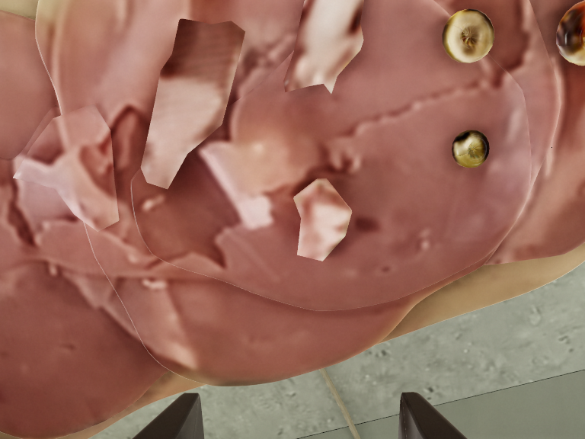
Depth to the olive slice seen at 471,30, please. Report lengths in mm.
Estimated at 187 millimetres.

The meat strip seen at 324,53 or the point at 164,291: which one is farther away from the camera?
The point at 164,291 is the farther one.

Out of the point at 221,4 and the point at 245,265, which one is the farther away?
Probably the point at 245,265.

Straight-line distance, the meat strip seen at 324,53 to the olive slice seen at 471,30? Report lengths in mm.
It comes to 42 millimetres.

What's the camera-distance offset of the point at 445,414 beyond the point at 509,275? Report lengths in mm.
Around 1153 millimetres deeper.

